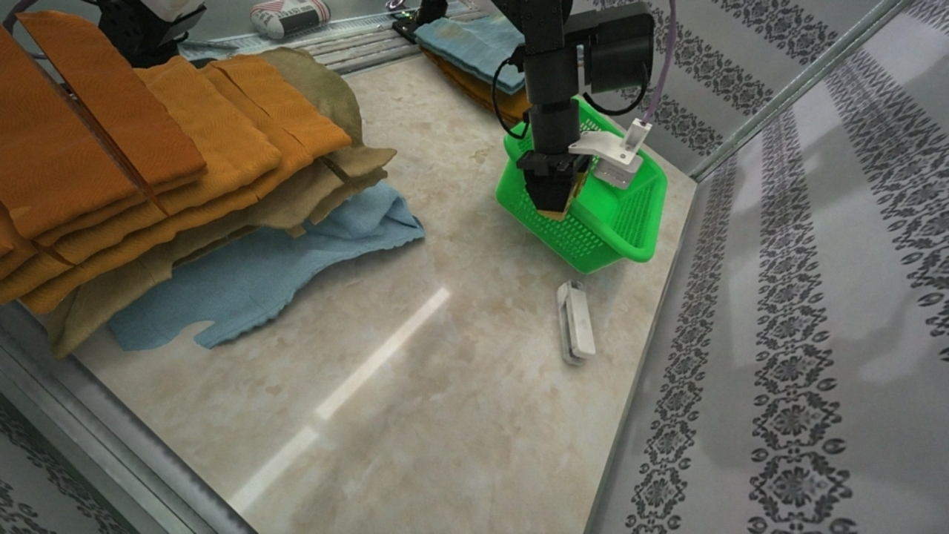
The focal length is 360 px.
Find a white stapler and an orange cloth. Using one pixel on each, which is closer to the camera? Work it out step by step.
White stapler: pixel (572, 334), depth ~ 49.5 cm
Orange cloth: pixel (61, 236), depth ~ 24.5 cm
Depths: 24.5 < 49.5
Closer to the camera: orange cloth
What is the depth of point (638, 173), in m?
0.739
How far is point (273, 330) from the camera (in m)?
0.387
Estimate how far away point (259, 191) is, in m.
0.320
